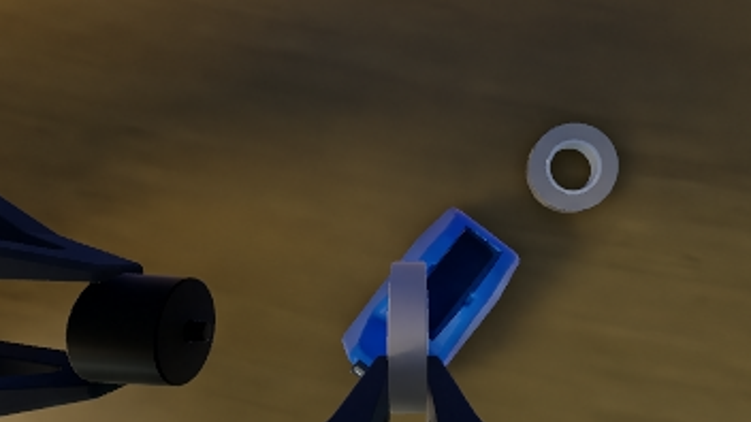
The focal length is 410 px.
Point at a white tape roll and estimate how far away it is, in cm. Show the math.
Pixel: (402, 331)
Endpoints: (408, 262), (408, 413)
Span in pixels = 413 - 262 = 151 px
Real span ~ 4.1 cm
Depth = focal length * real span / span in pixels = 410 * 4.1 / 151 = 11.1 cm
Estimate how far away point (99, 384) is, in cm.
8.7
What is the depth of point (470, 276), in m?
0.233
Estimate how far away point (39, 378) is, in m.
0.087
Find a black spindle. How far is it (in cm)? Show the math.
Pixel: (144, 307)
Endpoints: (140, 275), (140, 385)
Span in pixels = 385 - 275 = 110 px
Real span ~ 2.3 cm
Depth = focal length * real span / span in pixels = 410 * 2.3 / 110 = 8.6 cm
